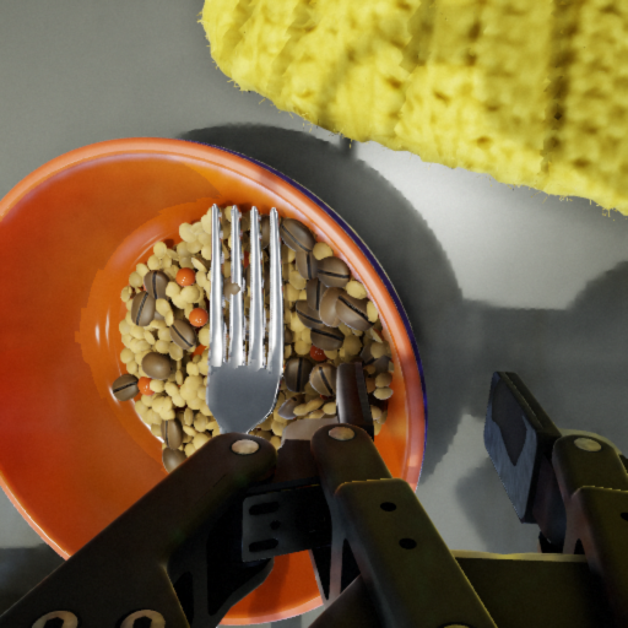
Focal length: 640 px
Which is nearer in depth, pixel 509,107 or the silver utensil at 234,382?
pixel 509,107

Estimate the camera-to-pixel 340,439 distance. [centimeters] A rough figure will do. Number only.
12

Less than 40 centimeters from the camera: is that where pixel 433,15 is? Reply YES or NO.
YES

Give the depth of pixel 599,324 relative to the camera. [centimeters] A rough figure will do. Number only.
18

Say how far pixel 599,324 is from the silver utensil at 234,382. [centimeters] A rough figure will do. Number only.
11

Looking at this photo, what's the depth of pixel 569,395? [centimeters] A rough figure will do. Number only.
19

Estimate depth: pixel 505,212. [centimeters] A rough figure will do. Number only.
18

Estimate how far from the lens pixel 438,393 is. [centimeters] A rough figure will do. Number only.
20

